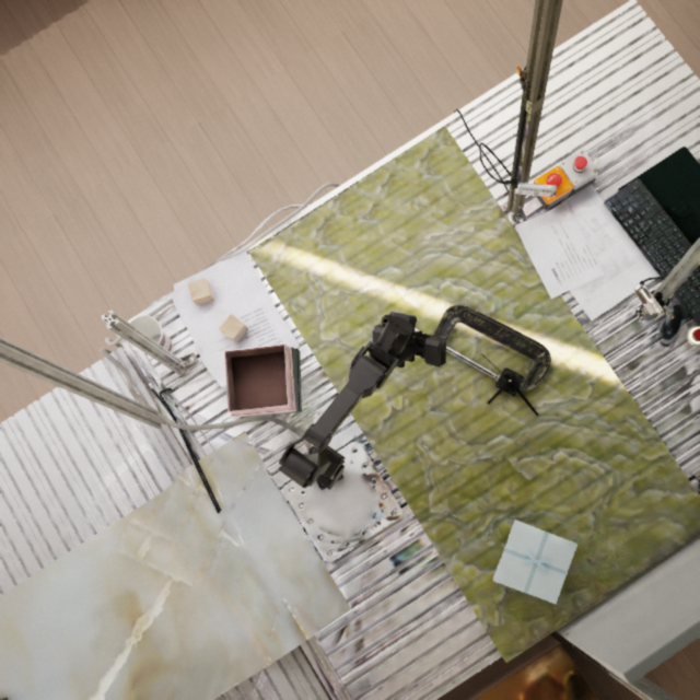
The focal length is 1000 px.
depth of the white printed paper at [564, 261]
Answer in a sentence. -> Along the camera's viewing axis, the white printed paper at [564, 261] is 2.53 m out.
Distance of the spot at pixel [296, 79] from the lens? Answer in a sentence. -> The z-distance from the camera to the spot at pixel [296, 79] is 3.52 m.
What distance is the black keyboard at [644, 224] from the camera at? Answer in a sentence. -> Judging by eye, the black keyboard at [644, 224] is 2.52 m from the camera.
